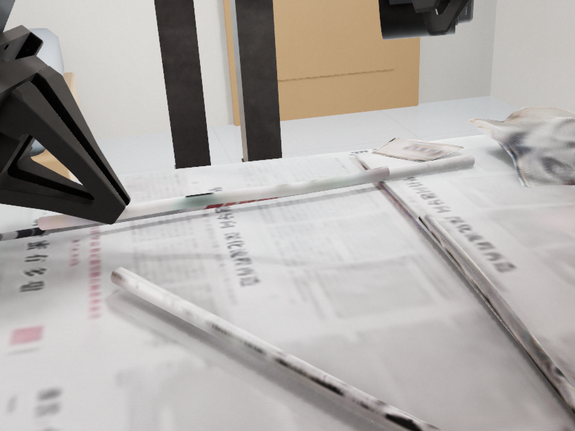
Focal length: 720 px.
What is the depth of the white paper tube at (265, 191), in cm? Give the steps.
Actual span ≈ 14.4 cm
Opposite edges: (121, 213), (389, 173)
Span in the image = √((389 − 121)² + (213 − 173)²) = 271 px
Depth = focal length × actual span ÷ span in the image = 720 × 14.4 ÷ 271 = 38.3 cm
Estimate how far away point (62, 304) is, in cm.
35.4
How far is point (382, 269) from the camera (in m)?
0.379
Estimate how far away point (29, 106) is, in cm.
34.3
